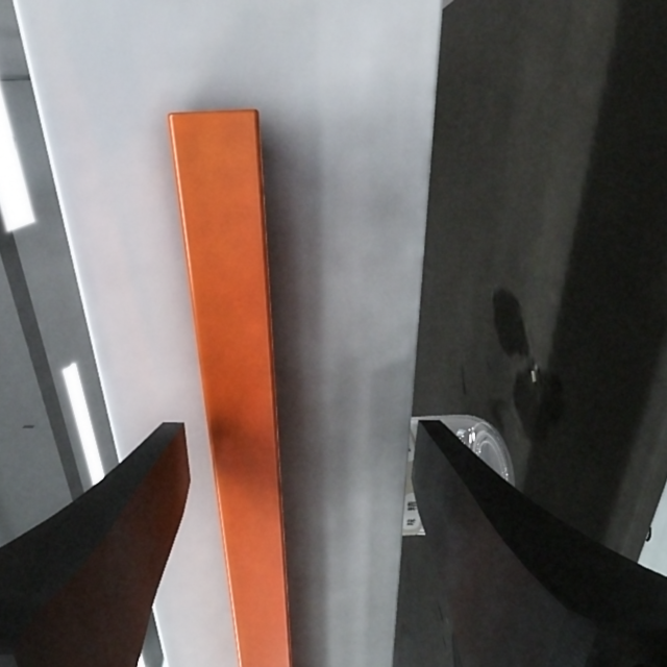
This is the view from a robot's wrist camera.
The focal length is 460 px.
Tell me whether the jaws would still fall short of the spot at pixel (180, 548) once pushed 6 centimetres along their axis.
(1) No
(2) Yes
(1)
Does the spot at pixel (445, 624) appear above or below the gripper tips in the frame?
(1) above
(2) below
(2)
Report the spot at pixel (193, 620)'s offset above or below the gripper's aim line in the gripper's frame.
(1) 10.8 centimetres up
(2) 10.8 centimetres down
(2)
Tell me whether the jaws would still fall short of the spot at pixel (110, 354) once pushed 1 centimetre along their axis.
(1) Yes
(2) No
(1)
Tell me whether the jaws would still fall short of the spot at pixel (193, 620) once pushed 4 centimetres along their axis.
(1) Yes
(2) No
(2)
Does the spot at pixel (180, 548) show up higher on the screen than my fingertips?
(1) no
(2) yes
(1)
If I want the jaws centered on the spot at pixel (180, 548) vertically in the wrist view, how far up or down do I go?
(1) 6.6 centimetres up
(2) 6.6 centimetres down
(2)
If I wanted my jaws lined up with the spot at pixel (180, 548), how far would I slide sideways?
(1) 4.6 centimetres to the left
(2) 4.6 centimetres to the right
(1)
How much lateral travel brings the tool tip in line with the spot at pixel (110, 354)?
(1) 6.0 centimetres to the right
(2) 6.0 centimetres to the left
(2)
